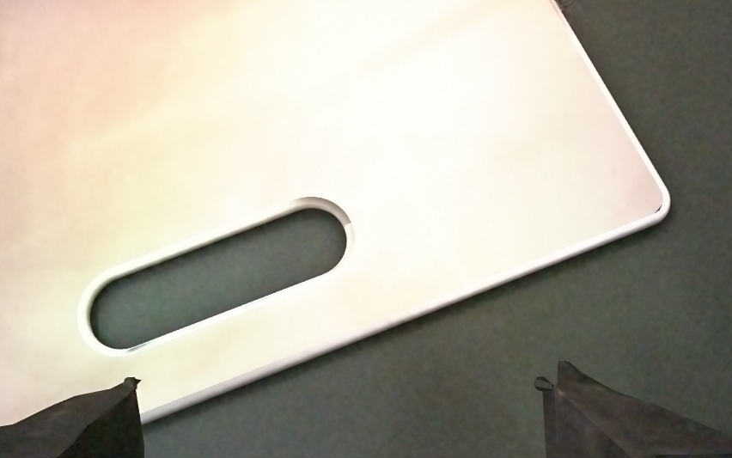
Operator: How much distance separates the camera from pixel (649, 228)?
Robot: ~9.2 in.
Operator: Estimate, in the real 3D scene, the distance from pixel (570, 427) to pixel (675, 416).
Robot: ~0.5 in.
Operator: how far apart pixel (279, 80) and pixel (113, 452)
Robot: ~7.0 in.
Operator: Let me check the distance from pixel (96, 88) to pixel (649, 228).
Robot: ~7.3 in.
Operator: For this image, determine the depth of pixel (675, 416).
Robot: ~3.4 in.
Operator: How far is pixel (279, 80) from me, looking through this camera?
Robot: ~10.0 in.
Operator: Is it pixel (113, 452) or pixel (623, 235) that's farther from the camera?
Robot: Pixel (623, 235).
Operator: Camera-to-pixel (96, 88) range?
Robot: ~10.1 in.
